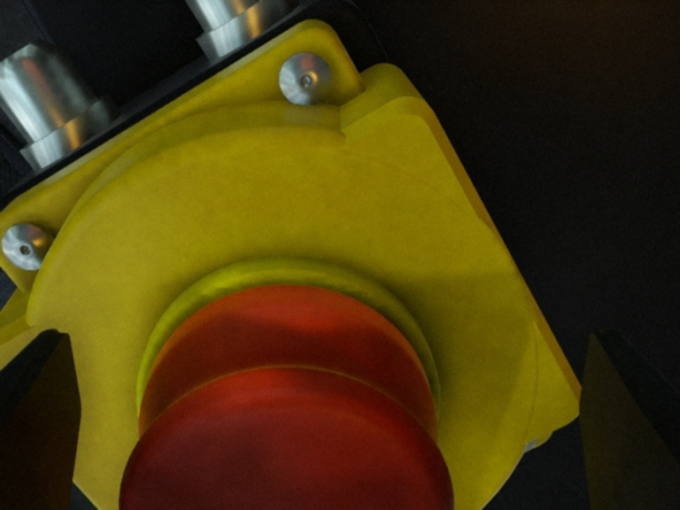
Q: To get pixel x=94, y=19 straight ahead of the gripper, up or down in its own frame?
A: For pointing at pixel x=94, y=19, the required vertical shift in the end effector's frame is up.
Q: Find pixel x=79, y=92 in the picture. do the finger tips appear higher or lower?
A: The finger tips are lower in the picture.
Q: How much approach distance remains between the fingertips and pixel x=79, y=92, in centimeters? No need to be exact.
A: Moving straight along its axis, the tool tip reaches the level of pixel x=79, y=92 after 5 cm.
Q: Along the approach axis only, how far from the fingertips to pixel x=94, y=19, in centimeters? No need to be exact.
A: Depth-wise, along the approach, pixel x=94, y=19 lies in front of the fingers by 7 cm.
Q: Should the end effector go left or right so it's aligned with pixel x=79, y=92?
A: Pixel x=79, y=92 is positioned to the gripper's left.
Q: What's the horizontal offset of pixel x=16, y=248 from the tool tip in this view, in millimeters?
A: To line the gripper up with pixel x=16, y=248, it needs to move 45 mm to the left.
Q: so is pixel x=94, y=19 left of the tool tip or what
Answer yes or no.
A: Yes.
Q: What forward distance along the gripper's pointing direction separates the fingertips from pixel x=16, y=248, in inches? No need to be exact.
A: Projected onto the approach axis, the distance from the fingertips to pixel x=16, y=248 comes to 1 in.
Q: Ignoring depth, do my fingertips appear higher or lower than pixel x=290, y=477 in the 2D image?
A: The fingertips are higher in the 2D image.
